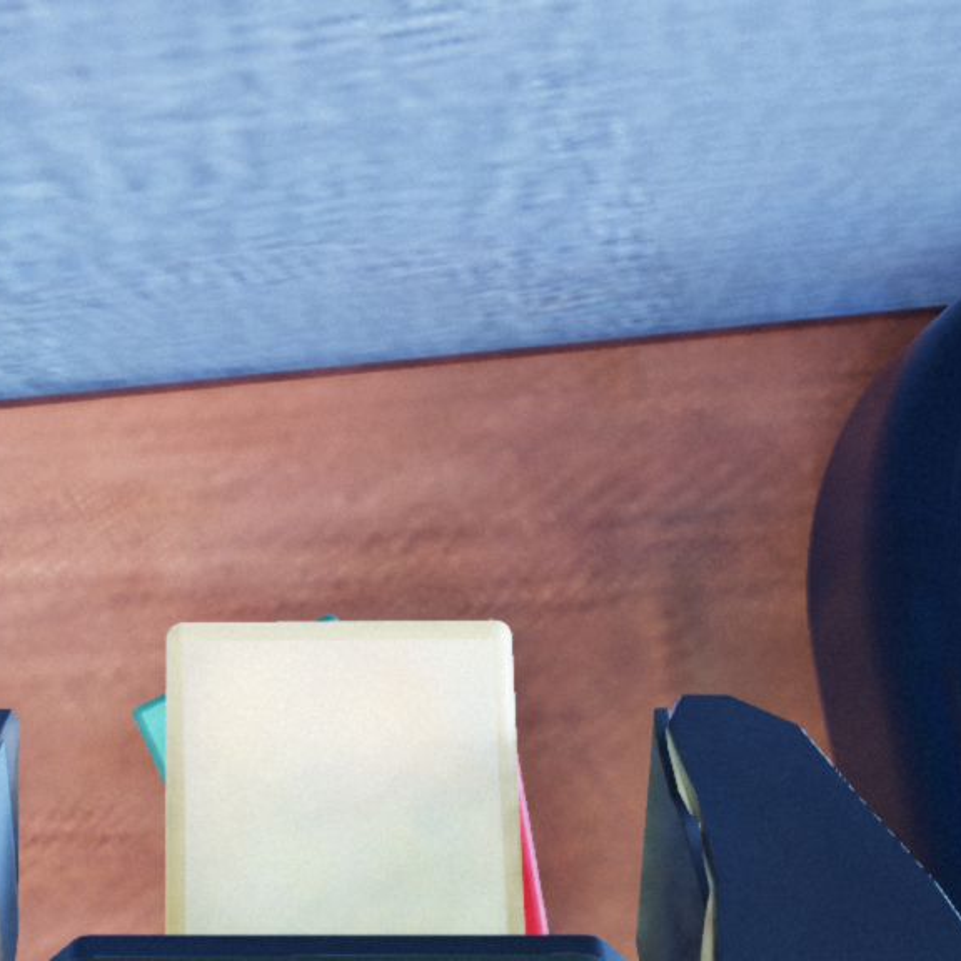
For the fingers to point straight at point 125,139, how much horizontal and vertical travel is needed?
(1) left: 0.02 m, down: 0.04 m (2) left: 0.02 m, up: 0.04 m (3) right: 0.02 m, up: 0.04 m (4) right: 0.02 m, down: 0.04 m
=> 2
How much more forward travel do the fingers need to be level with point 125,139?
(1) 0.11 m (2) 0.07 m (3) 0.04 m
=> 2
